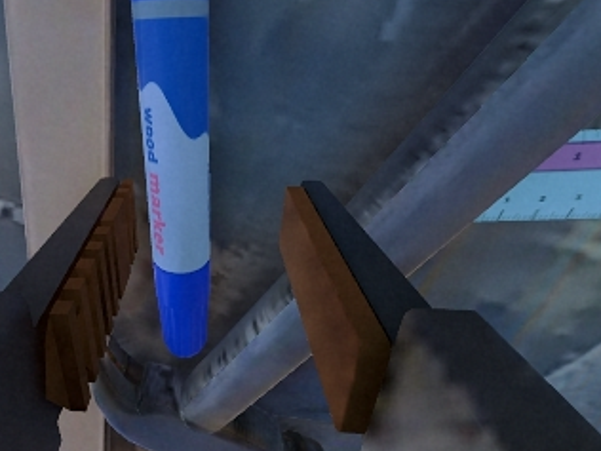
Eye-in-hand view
Q: How far does the surface at (x=417, y=246) lie from the point of view of this shot?
A: 4 inches
Q: the depth at the surface at (x=278, y=313)?
A: 5 inches
Q: For my depth test, please say which of the surface at (x=246, y=351) and the surface at (x=25, y=174) is the farther object.
A: the surface at (x=246, y=351)
Q: Please give distance of the surface at (x=244, y=362) from the surface at (x=278, y=313).
A: 1 inch
Q: How much distance lies between the surface at (x=25, y=174) and the surface at (x=390, y=210), point to point?
A: 4 inches
